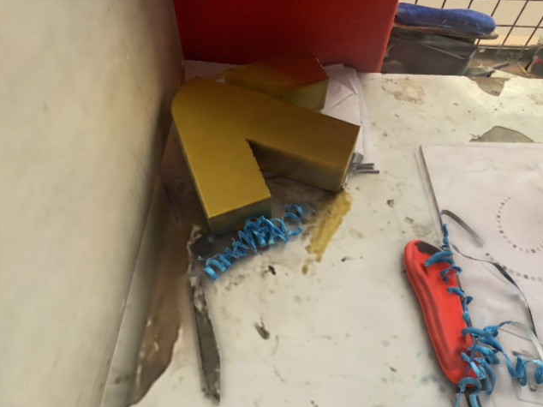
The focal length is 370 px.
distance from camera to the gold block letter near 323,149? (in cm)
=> About 47.5 cm
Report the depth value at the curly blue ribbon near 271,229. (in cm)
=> About 44.6 cm
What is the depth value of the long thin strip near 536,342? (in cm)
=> About 37.8 cm
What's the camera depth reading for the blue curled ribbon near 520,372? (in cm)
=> About 37.0 cm
